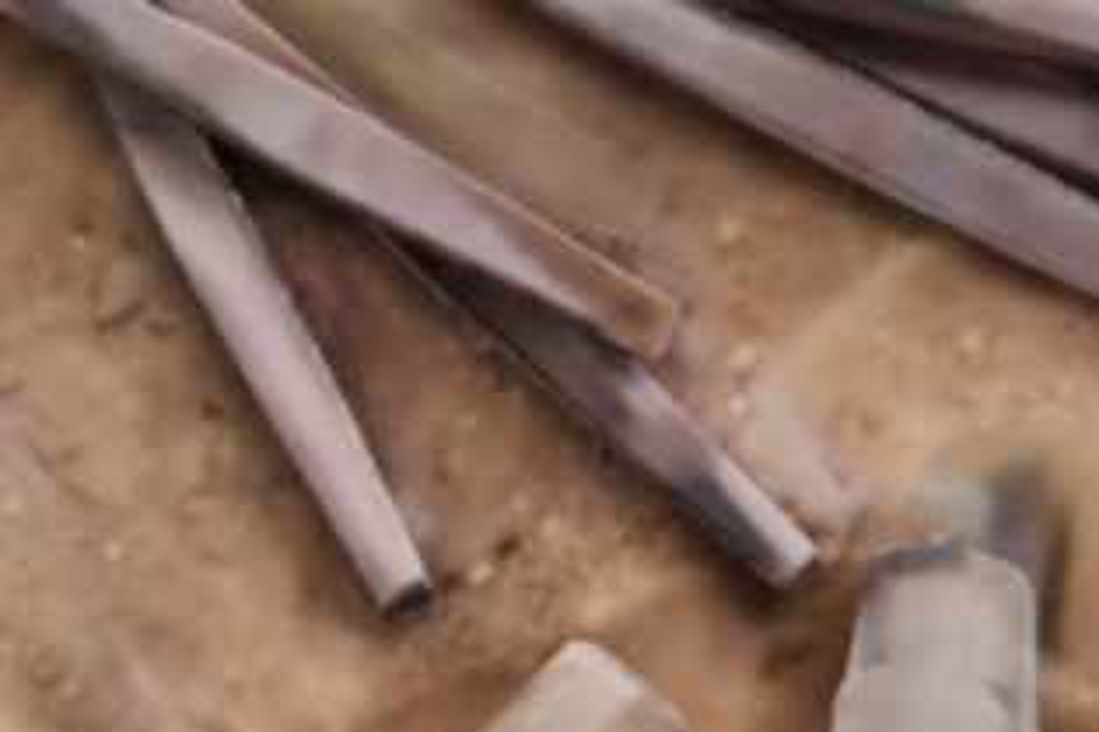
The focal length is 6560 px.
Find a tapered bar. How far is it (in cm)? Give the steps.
Pixel: (180, 187)
Opposite edges: (227, 346), (297, 306)
Apparent span = √((297 − 227)² + (346 − 306)²) = 81 px
True span ≈ 1.8 cm
Depth = focal length × true span ÷ apparent span = 6560 × 1.8 ÷ 81 = 145.8 cm
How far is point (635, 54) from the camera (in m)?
1.475
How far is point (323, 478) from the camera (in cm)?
145.3
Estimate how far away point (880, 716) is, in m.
1.391
